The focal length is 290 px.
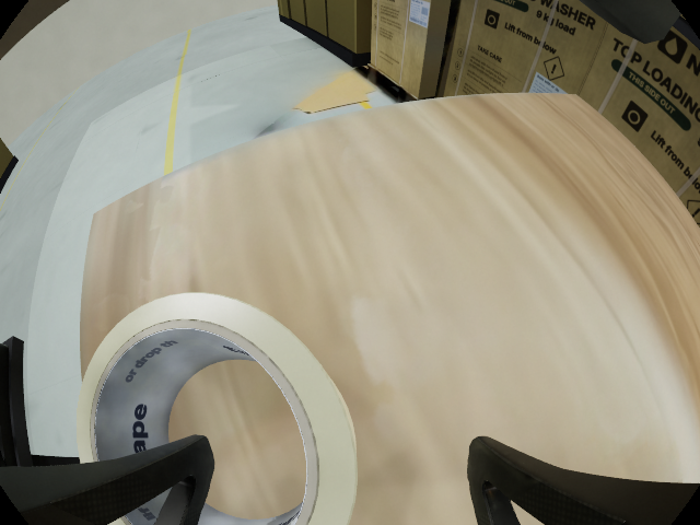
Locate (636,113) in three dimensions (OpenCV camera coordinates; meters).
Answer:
(0.762, -0.398, 0.407)

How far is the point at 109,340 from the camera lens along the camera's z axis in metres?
0.073

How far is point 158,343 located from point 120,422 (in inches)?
1.52

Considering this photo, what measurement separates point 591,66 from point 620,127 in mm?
192

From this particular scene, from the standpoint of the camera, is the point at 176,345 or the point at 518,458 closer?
the point at 518,458

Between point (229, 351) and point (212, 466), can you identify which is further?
point (229, 351)

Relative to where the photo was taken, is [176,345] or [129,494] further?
[176,345]

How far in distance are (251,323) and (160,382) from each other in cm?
6.3

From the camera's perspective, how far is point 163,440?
0.093 metres

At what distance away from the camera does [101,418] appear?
61mm

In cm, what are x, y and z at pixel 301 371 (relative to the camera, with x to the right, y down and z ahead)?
(-1.3, 2.9, 7.1)

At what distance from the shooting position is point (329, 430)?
0.064 meters

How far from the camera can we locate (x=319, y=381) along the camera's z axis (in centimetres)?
7.0

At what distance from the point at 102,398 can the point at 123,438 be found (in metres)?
0.020

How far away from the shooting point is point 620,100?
16.99 inches

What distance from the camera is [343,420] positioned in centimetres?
6.5

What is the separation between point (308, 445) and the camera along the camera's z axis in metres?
0.061
